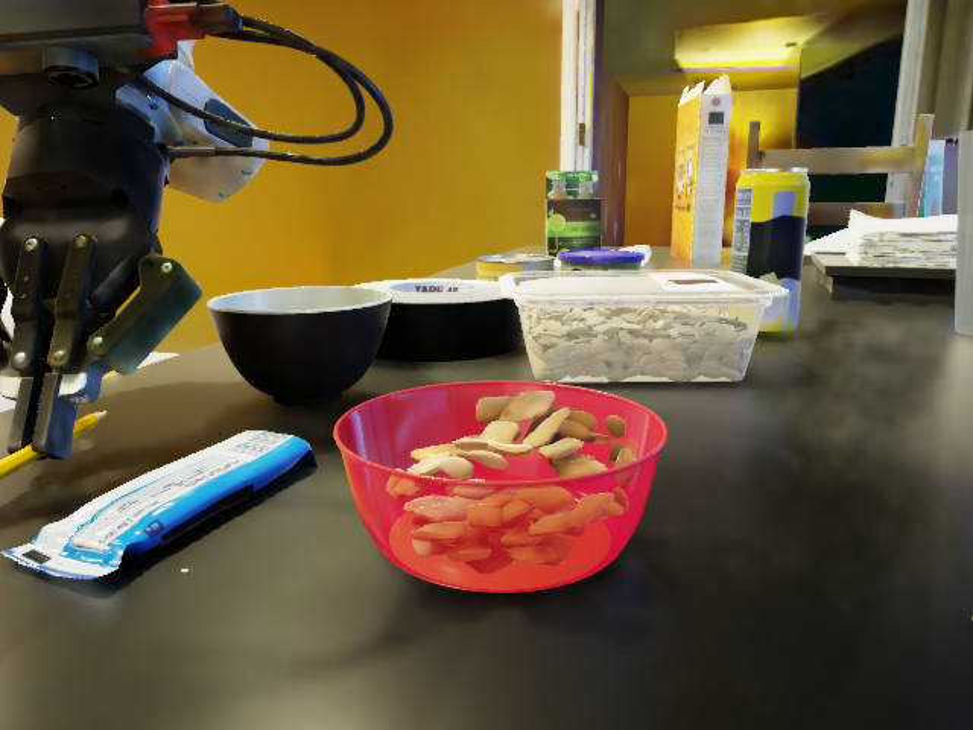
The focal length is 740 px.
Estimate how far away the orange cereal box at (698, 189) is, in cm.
123.9
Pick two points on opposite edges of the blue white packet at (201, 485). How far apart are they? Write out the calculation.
Actual size ~ 12.1 cm
Edges: (36, 568), (297, 438)
Size in the image = sqrt((297 - 36)**2 + (568 - 438)**2) = 292 px
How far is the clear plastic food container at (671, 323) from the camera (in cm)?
48.8
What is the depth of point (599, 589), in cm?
24.6
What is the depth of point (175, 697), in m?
0.20
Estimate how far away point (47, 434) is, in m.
0.34
